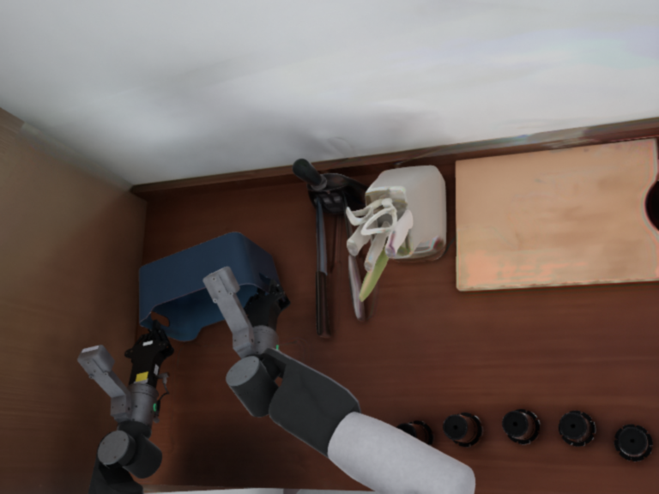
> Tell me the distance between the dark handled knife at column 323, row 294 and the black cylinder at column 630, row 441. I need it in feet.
1.9 ft
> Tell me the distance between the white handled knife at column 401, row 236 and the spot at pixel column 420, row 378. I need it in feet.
1.1 ft
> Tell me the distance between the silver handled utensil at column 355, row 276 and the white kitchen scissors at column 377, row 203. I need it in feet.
0.7 ft
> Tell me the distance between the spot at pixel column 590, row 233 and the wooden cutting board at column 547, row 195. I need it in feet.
0.3 ft
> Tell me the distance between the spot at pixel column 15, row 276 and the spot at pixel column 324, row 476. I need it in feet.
2.1 ft
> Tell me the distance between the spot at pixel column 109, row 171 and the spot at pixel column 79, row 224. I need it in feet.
0.5 ft
